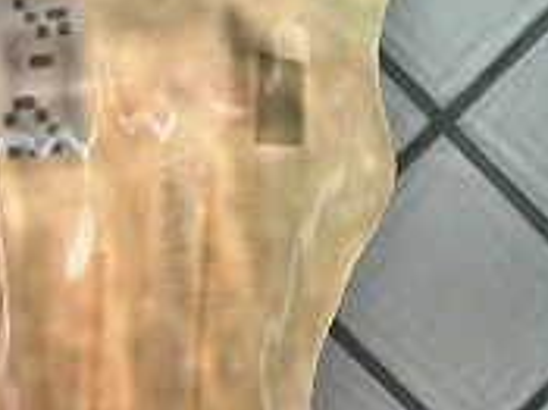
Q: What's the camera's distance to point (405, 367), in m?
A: 0.206 m
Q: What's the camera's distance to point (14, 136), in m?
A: 0.162 m
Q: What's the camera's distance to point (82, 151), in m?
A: 0.163 m
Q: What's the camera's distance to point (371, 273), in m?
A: 0.204 m
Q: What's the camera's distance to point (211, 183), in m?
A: 0.167 m
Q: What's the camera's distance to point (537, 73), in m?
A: 0.205 m
